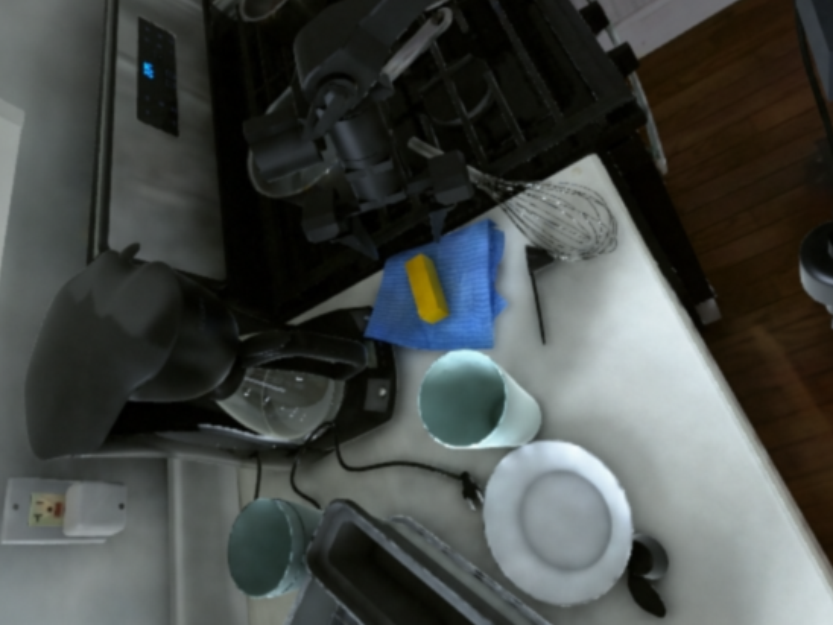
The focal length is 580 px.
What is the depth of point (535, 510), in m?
0.571
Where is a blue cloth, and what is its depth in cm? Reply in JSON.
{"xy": [481, 256], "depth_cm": 69.6}
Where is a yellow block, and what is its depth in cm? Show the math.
Pixel: (437, 303)
Endpoints: (416, 256), (436, 320)
Size in pixels = √((436 - 416)² + (320 - 256)²) = 67 px
Actual size ≈ 8.5 cm
Distance from the camera = focal length · actual size / size in pixels = 580 · 8.5 / 67 = 73.6 cm
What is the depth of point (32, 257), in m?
0.761
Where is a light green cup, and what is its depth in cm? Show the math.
Pixel: (467, 414)
Endpoints: (431, 366), (512, 446)
Size in pixels = √((512 - 431)² + (446 - 366)²) = 114 px
Actual size ≈ 11.6 cm
Distance from the camera = focal length · actual size / size in pixels = 580 · 11.6 / 114 = 59.0 cm
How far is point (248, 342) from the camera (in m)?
0.598
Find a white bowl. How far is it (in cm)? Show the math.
Pixel: (555, 528)
Endpoints: (505, 574), (610, 470)
Size in pixels = √((610 - 505)² + (574 - 470)²) = 148 px
Actual size ≈ 13.7 cm
Distance from the camera = focal length · actual size / size in pixels = 580 · 13.7 / 148 = 53.7 cm
